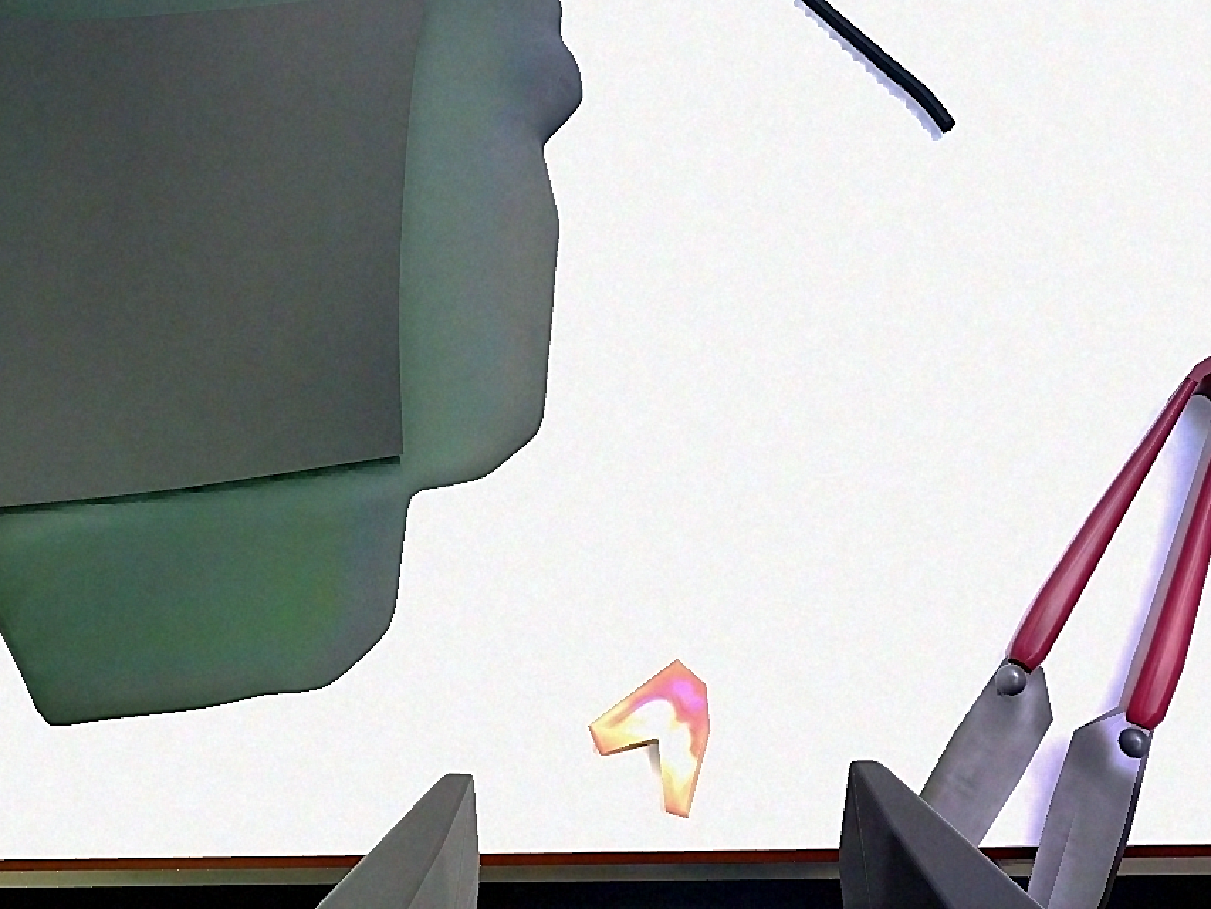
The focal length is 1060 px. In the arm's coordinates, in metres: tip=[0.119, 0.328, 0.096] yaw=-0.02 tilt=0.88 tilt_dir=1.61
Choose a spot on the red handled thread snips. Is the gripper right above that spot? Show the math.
Red handled thread snips: at (1110, 774)
Where the gripper would land: (675, 855)
Error right in the picture ≈ 0.061 m
Error up in the picture ≈ 0.010 m
Picture right, in the arm's axes = (cos(yaw), sin(yaw)) = (cos(-0.02), sin(-0.02)) = (1.000, -0.020)
Picture up, in the arm's axes = (-sin(yaw), cos(yaw)) = (0.020, 1.000)
Move = error right × picture right + error up × picture up = 0.061 × (1.000, -0.020) + 0.010 × (0.020, 1.000) = (0.061, 0.009) m
Target = tip + move = (0.119, 0.328) + (0.061, 0.009) = (0.180, 0.337) m
Distance to move = √(0.061² + 0.009²) = 0.062 m
Lined up (within 0.02 m)? 0.062 ≥ 0.02, so no
